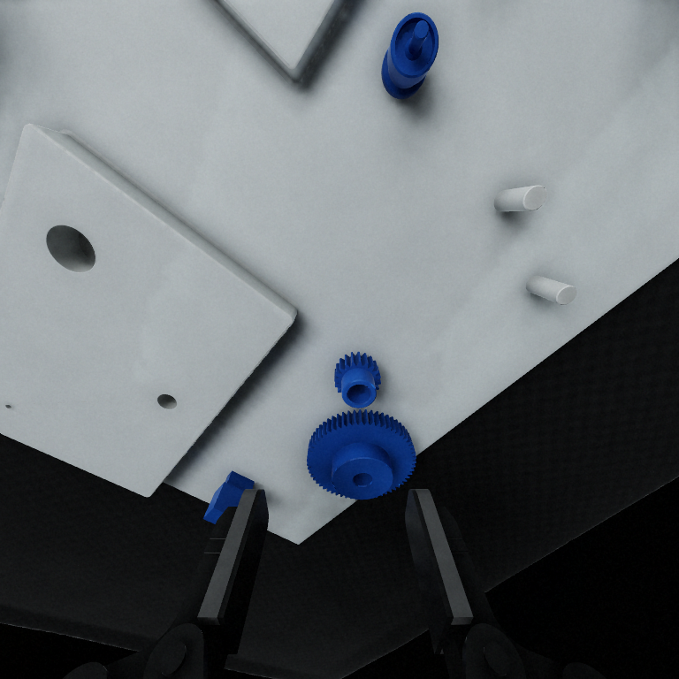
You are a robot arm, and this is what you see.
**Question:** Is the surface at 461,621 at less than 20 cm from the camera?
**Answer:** yes

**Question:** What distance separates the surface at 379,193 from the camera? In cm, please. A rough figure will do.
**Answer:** 10 cm

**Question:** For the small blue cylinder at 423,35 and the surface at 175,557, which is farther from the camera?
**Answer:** the surface at 175,557

